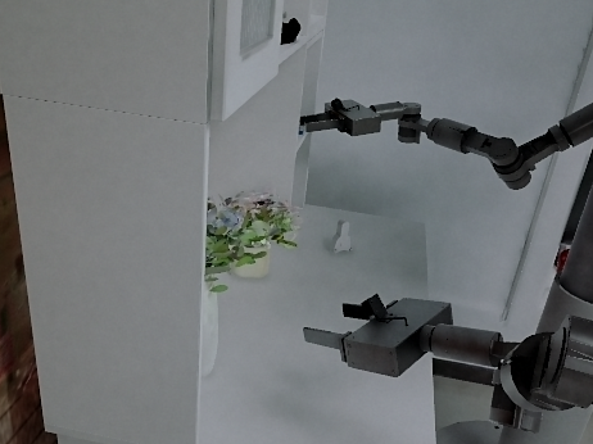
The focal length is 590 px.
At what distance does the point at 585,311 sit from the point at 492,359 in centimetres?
48.4

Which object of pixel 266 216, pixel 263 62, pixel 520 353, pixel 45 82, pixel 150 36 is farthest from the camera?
pixel 266 216

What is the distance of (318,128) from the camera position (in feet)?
4.926

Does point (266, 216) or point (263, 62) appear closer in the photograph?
point (263, 62)

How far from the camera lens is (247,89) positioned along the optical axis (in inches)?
28.94

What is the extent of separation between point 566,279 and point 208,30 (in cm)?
89.2

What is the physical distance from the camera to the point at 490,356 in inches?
29.35

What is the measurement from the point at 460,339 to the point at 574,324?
353 mm

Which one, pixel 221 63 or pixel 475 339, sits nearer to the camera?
pixel 221 63

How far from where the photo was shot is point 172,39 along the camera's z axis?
619 millimetres

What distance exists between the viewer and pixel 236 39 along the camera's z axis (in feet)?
2.136

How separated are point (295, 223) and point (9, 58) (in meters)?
0.807

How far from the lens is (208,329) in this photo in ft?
3.178

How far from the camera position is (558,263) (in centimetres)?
224.7

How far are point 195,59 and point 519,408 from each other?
537mm

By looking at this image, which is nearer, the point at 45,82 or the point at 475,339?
the point at 45,82

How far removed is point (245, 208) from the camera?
137.9 centimetres

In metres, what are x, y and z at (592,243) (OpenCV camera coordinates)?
(0.555, 0.040, 1.098)

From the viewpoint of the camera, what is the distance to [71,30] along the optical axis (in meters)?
0.635

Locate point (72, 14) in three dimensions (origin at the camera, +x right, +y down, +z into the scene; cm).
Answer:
(-23.6, -21.9, 62.8)

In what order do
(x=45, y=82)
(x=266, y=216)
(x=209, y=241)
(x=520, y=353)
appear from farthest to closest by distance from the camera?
(x=266, y=216)
(x=209, y=241)
(x=45, y=82)
(x=520, y=353)

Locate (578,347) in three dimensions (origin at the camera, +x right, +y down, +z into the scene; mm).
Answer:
(200, 89, 414)

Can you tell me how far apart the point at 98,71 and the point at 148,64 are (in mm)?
60
